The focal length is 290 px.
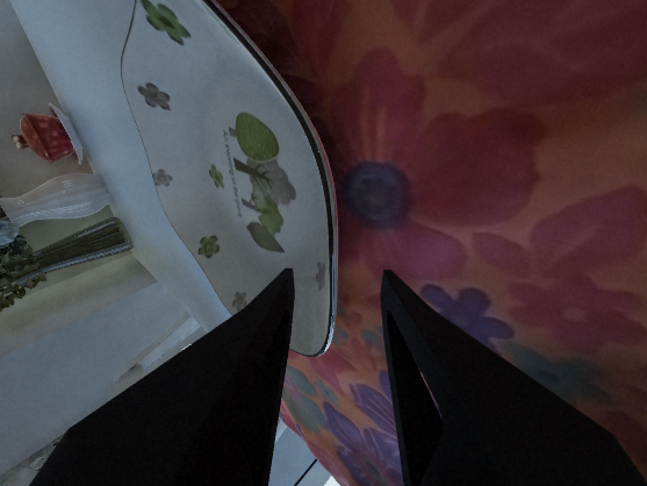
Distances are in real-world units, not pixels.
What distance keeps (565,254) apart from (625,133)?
36 millimetres

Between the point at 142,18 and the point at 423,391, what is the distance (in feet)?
0.65

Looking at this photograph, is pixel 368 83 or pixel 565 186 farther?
pixel 368 83

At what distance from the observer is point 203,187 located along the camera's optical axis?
23.4 centimetres

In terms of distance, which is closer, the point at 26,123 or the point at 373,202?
the point at 373,202

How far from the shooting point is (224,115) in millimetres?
177

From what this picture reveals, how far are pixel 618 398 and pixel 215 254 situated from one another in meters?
0.24

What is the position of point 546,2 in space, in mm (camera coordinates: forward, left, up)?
(64, -53, 57)

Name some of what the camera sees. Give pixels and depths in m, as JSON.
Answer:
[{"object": "white vase", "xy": [23, 209], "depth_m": 0.614}, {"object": "green glass vase", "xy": [114, 242], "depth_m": 0.735}, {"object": "red lid", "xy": [24, 127], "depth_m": 0.600}, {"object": "white angular dish", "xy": [199, 91], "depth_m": 0.180}, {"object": "red teacup", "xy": [58, 137], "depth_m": 0.626}]

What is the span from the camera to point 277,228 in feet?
0.62

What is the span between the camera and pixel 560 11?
0.208 ft

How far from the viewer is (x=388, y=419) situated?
0.20m

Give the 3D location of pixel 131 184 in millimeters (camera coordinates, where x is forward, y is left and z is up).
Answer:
(492, 310, 98)

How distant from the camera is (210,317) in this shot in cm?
49.3

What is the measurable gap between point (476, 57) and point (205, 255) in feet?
0.73

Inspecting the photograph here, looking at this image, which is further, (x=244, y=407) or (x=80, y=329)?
(x=80, y=329)

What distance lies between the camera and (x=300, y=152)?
0.14 metres

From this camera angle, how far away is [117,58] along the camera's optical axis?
297 mm
